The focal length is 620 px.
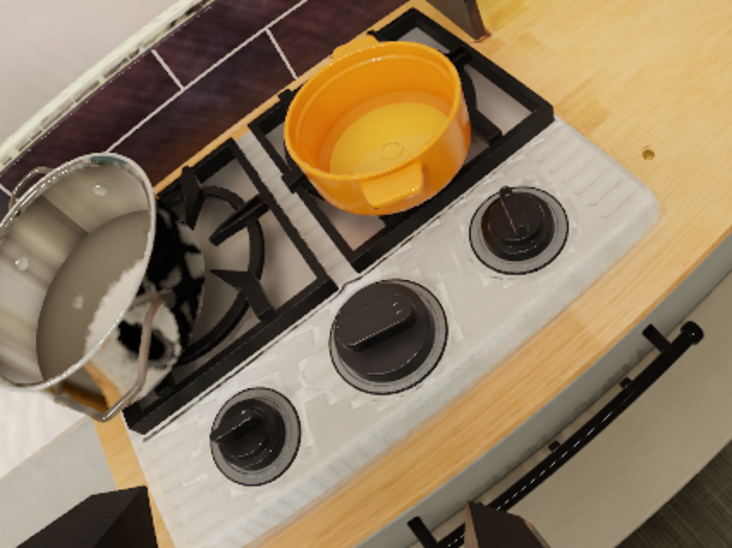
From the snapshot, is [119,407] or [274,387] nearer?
[119,407]

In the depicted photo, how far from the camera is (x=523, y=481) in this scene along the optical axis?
0.952 ft

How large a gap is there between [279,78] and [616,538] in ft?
1.233

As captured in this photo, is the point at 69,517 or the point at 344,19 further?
the point at 344,19

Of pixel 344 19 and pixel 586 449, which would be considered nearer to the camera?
pixel 586 449

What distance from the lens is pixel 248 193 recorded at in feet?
1.231

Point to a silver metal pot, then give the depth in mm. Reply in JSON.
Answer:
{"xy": [129, 308], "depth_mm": 269}

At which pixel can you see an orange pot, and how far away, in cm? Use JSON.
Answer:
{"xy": [385, 121], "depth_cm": 33.4}

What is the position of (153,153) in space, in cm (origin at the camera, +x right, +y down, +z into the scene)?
(-15.2, -8.3, 41.6)

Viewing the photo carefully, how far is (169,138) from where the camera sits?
0.415 metres

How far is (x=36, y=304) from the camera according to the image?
357 mm

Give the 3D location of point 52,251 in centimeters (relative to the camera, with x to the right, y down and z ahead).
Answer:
(-20.1, -0.9, 36.2)

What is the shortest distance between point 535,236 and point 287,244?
13.9 centimetres

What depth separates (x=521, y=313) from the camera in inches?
11.14

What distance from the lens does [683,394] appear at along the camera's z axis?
0.327 metres

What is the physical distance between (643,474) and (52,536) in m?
0.327

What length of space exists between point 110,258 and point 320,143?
0.148 metres

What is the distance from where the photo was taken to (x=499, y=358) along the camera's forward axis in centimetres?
29.1

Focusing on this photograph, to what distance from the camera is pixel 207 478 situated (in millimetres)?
298
